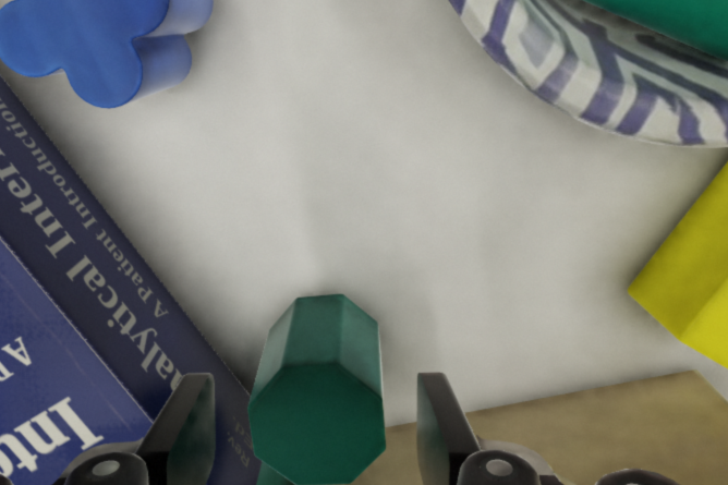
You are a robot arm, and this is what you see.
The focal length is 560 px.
Can you estimate how wide the teal green block at (x=330, y=380) actually is?
Answer:
Best guess: 1.4 inches.
Depth estimate for the teal green block at (x=330, y=380), please.
Answer:
5.9 inches, roughly.
Need depth of the blue block at (x=79, y=23) from the camera.
Answer:
I'd estimate 5.0 inches.
